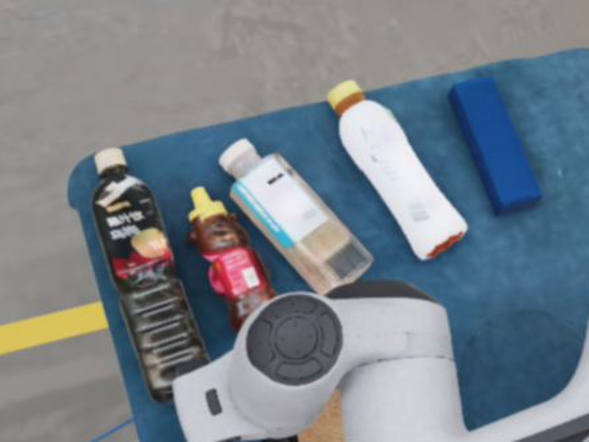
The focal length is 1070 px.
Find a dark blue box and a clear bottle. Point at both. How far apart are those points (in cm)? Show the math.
Dark blue box: at (478, 124), depth ≈ 127.5 cm
Clear bottle: at (295, 215), depth ≈ 115.7 cm
Gap across the image ≈ 22.7 cm
Depth gap = 127.5 − 115.7 = 11.8 cm
Distance = √(gap across the image² + depth gap²) = √(22.7² + 11.8²) = 25.6 cm
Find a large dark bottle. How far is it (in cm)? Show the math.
Position in the image: (138, 254)
Edges: (119, 292), (173, 274)
Apparent span = √((173 − 119)² + (292 − 274)²) = 57 px
Actual span ≈ 5.6 cm
Depth = focal length × actual span / apparent span = 1070 × 5.6 / 57 = 105.1 cm
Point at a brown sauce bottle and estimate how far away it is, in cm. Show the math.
Position in the image: (213, 239)
Edges: (209, 278), (258, 253)
Apparent span = √((258 − 209)² + (278 − 253)²) = 55 px
Actual span ≈ 5.7 cm
Depth = focal length × actual span / apparent span = 1070 × 5.7 / 55 = 110.9 cm
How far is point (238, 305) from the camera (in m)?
1.107
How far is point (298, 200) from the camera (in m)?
1.164
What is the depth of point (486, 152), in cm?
126.3
